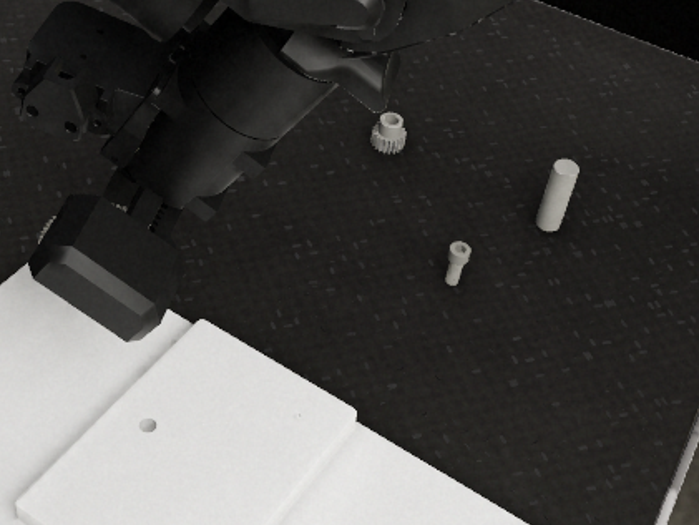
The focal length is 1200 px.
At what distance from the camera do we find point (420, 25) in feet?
1.50

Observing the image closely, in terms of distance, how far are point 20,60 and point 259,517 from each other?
0.41 m

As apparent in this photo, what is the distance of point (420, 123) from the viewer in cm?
83.5

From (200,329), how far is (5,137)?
22.0cm

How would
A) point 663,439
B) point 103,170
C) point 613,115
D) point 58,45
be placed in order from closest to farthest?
point 58,45 → point 663,439 → point 103,170 → point 613,115

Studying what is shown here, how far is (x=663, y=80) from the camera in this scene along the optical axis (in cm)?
90.1

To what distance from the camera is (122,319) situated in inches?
20.68

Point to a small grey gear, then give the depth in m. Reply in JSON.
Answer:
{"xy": [392, 137], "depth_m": 0.802}

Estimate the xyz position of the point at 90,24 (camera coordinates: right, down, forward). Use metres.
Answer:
(-0.120, -0.110, 0.550)

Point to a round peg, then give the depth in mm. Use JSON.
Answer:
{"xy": [552, 215], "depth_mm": 764}

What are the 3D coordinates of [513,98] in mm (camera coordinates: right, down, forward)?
(118, -117, 866)

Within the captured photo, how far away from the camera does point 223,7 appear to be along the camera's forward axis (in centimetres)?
90.1

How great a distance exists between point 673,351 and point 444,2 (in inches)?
13.66

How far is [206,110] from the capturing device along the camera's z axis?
51.7 centimetres

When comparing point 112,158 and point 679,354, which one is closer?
point 112,158

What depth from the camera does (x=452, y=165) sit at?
80.9cm

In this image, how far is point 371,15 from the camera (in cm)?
44.5

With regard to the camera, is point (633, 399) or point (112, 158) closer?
point (112, 158)

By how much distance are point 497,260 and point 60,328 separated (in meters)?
0.27
